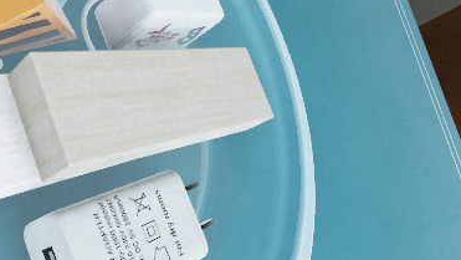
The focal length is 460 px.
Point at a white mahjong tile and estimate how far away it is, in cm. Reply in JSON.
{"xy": [149, 1], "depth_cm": 15.0}
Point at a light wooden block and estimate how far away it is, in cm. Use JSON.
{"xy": [133, 110], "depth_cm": 12.6}
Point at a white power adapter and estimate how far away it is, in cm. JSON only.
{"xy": [100, 249], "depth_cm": 11.3}
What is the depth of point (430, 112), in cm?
43.2
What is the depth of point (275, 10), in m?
0.28
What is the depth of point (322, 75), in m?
0.30
